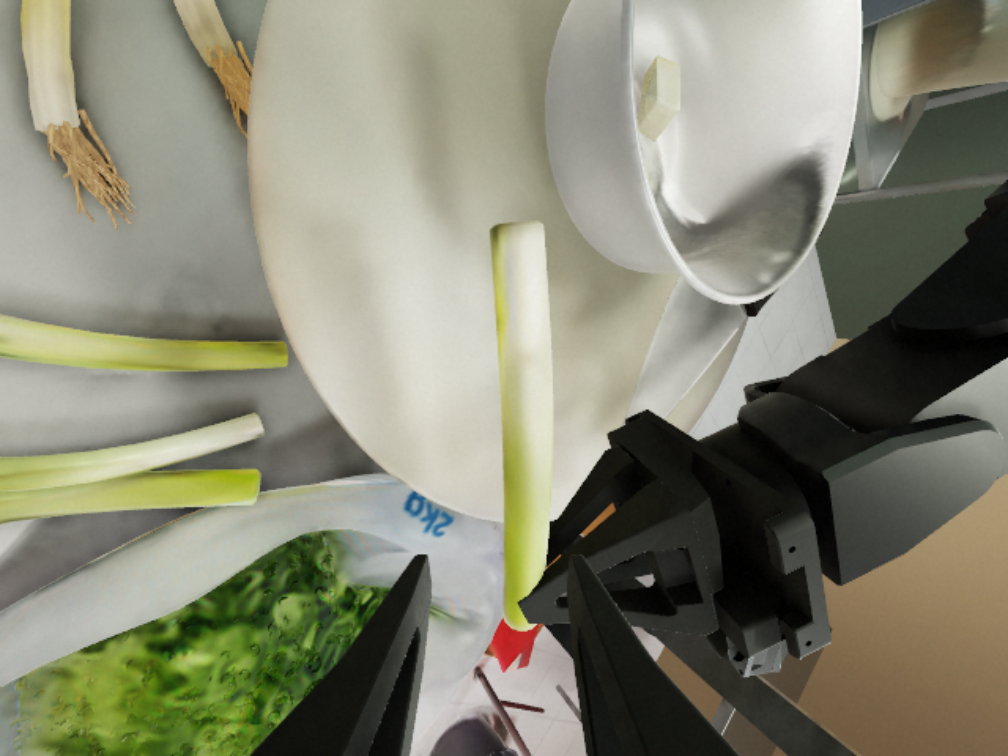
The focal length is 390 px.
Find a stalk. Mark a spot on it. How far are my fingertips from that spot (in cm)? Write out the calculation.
Where the fingertips would meet: at (499, 570), depth ≈ 10.1 cm
Stalk: at (518, 293), depth ≈ 12.4 cm
Ahead = object depth − fingertip depth = 12.4 − 10.1 = 2.3 cm
Right of the fingertips ≈ 0.6 cm
Down from the fingertips ≈ -7.7 cm
Distance = √(ahead² + right² + down²) = √(2.3² + 0.6² + (-7.7)²) = 8.1 cm
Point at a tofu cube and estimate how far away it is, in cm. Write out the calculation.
Pixel: (652, 103)
Edges: (641, 96), (680, 101)
Size in the image = √((680 − 641)² + (101 − 96)²) = 39 px
Real size ≈ 2.1 cm
Depth = focal length × real size ÷ size in the image = 390 × 2.1 ÷ 39 = 21.0 cm
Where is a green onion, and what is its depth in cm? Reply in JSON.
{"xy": [207, 41], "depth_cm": 18.9}
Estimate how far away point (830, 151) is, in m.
0.208
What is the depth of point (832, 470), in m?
0.140
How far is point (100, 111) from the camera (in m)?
0.185
